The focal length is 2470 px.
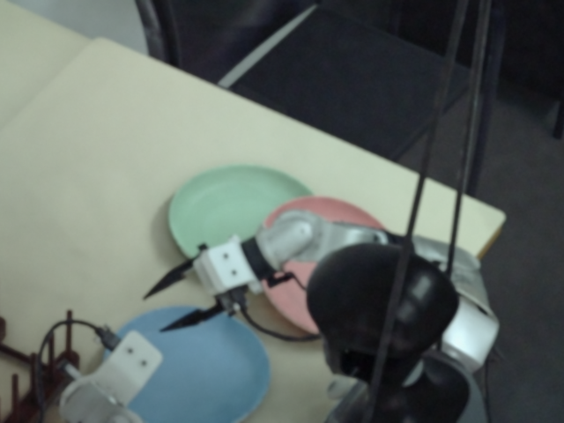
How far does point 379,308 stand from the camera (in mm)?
2286

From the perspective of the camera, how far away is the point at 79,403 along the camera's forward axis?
8.079 ft

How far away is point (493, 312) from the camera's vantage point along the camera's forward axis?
401.8 cm

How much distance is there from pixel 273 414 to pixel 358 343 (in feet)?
1.750

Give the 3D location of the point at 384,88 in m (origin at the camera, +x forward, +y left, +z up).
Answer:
(3.725, -0.155, 0.185)

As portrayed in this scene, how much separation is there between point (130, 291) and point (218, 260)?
1.182ft

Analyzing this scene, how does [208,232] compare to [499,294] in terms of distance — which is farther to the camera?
[499,294]

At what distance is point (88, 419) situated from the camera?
2.453 m

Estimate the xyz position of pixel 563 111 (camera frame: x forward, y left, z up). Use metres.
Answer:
(4.273, -0.487, 0.173)

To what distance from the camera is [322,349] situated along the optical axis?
290.1 centimetres

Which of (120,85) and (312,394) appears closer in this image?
(312,394)

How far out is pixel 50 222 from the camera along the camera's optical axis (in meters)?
3.012

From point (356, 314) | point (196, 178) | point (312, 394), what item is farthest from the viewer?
point (196, 178)

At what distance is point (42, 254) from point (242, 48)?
837 millimetres

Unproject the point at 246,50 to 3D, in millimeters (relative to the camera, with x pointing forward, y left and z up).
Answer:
(3737, 54, 243)

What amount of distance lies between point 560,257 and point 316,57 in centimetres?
62.6

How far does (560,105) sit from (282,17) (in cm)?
69.1

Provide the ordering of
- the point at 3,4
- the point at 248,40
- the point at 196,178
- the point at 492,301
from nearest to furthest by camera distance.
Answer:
the point at 196,178
the point at 3,4
the point at 248,40
the point at 492,301

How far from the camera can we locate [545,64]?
4.252 m

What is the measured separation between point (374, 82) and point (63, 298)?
0.949m

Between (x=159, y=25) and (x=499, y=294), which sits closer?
(x=159, y=25)

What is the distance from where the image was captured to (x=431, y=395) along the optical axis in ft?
7.882

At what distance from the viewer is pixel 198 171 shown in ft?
10.154
